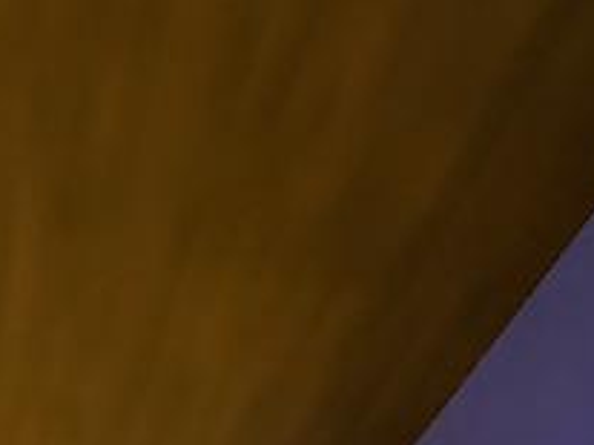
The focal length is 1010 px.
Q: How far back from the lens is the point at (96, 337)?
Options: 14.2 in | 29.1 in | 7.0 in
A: 29.1 in
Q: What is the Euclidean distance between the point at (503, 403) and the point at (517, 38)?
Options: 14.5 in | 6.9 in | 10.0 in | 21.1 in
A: 10.0 in
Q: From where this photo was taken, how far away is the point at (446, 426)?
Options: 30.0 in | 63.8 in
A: 30.0 in
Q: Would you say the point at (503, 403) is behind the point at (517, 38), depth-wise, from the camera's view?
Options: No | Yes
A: Yes
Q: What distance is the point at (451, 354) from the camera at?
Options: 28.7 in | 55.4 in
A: 28.7 in
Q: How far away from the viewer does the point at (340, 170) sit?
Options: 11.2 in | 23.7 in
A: 23.7 in
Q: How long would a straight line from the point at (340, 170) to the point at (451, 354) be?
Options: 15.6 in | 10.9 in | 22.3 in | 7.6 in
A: 7.6 in
